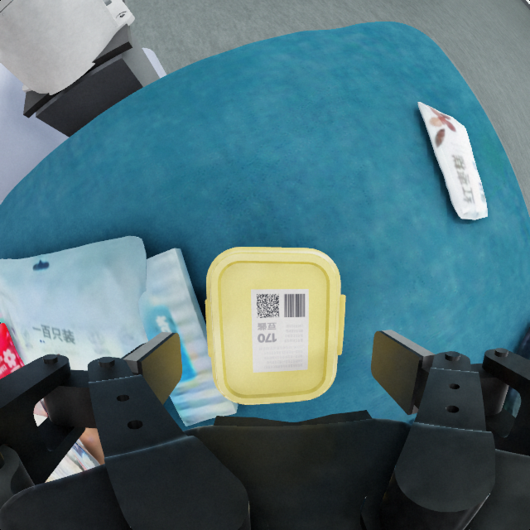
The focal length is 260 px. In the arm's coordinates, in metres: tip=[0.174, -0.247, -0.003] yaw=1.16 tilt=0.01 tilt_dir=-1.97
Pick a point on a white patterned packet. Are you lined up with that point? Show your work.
White patterned packet: at (445, 134)
Spot straight below the gripper: (275, 333)
Offset right in the picture ≈ 0.159 m
Offset up in the picture ≈ 0.156 m
Picture right, in the arm's axes = (cos(yaw), sin(yaw)) = (cos(1.16), sin(1.16)) = (0.399, 0.917)
Picture up, in the arm's axes = (-sin(yaw), cos(yaw)) = (-0.917, 0.399)
Move = offset right × picture right + offset up × picture up = 0.159 × (0.399, 0.917) + 0.156 × (-0.917, 0.399) = (-0.080, 0.208) m
New position = tip + move = (0.174, -0.247) + (-0.080, 0.208) = (0.094, -0.039) m
Length of the move = √((-0.080)² + 0.208²) = 0.223 m
Lined up (within 0.02 m)? 0.223 ≥ 0.02, so no
